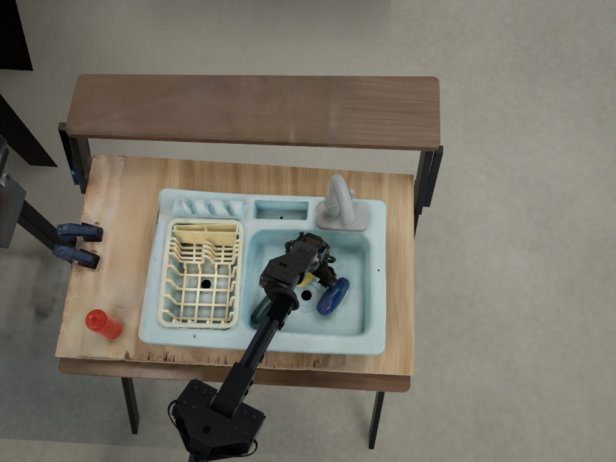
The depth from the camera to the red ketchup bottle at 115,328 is 40.4 inches.
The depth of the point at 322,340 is 38.4 inches.
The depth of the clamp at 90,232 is 43.1 inches.
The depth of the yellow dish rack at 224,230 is 41.4 inches.
